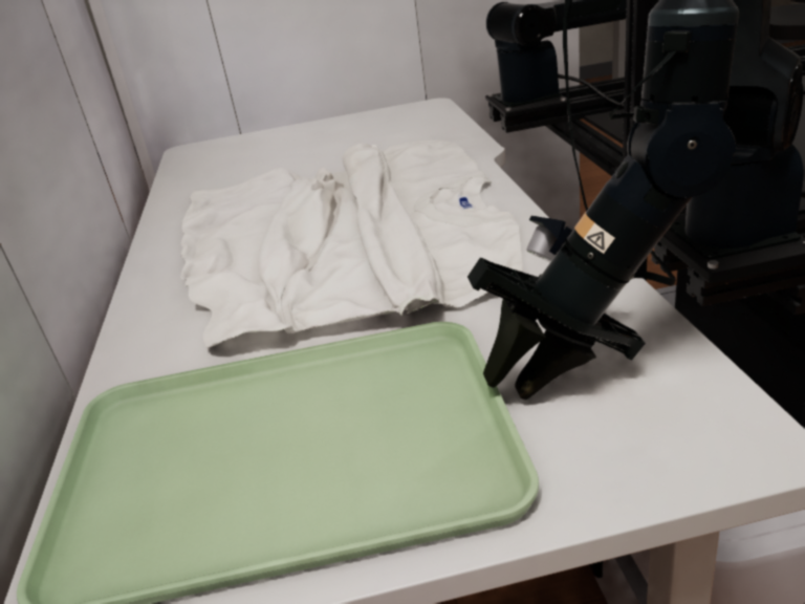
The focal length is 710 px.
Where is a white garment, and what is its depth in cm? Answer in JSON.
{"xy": [440, 222], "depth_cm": 92.9}
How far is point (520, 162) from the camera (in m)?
1.693
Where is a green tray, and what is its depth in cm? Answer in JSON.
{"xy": [279, 444], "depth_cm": 60.1}
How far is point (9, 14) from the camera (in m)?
0.792
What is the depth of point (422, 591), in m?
0.470
